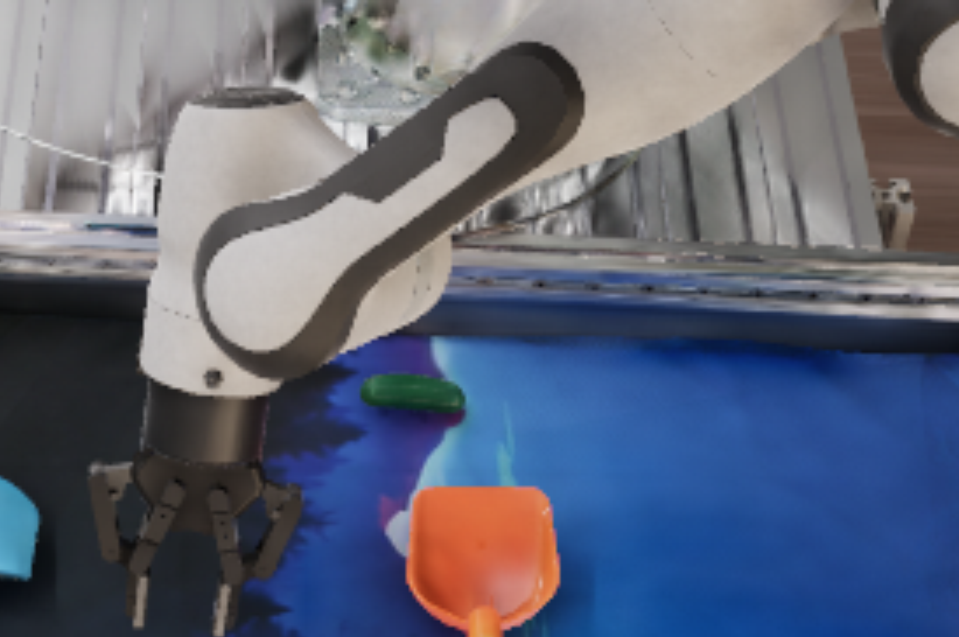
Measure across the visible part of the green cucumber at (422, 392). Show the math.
Physical span ≈ 7.5 cm
Endpoints: (361, 387), (464, 397)
Span in the image = sqrt((464 - 361)^2 + (397 - 387)^2) = 103 px
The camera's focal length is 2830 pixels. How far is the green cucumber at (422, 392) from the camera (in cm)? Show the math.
Distance from the camera = focal length * physical span / span in the image = 2830 * 7.5 / 103 = 206.1 cm
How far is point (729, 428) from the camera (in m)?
2.048
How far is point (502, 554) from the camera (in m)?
1.923
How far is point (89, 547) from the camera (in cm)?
194.7
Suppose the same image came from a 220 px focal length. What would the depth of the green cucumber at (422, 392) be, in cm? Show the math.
Distance from the camera = focal length * physical span / span in the image = 220 * 7.5 / 103 = 16.0 cm
